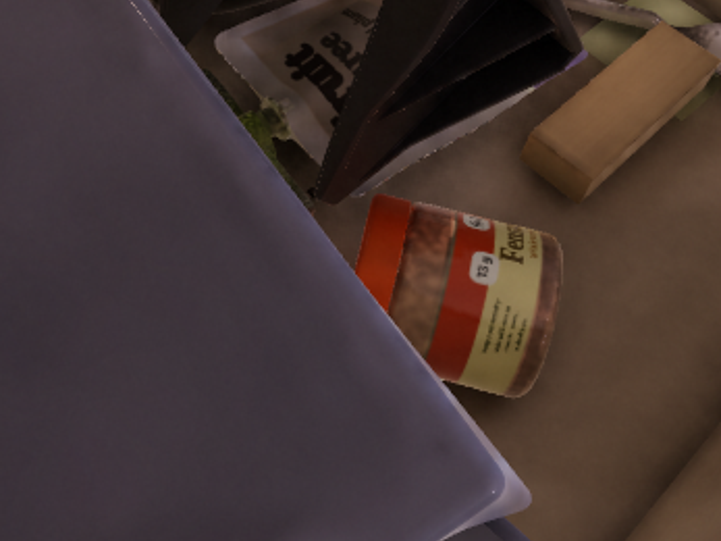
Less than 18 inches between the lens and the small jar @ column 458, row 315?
Yep.
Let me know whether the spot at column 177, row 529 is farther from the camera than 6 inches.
Nope.
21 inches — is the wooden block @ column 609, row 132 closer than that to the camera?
Yep.
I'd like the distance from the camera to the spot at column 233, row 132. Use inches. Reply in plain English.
I'd say 4.6 inches.
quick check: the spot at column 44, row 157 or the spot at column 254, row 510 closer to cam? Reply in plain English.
I'd say the spot at column 254, row 510.
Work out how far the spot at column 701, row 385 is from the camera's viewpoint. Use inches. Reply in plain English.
Around 10.6 inches.
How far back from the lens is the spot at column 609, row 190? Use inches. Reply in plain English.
Its depth is about 11.9 inches.
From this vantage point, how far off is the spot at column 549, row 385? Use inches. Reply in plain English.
It's 10.3 inches away.
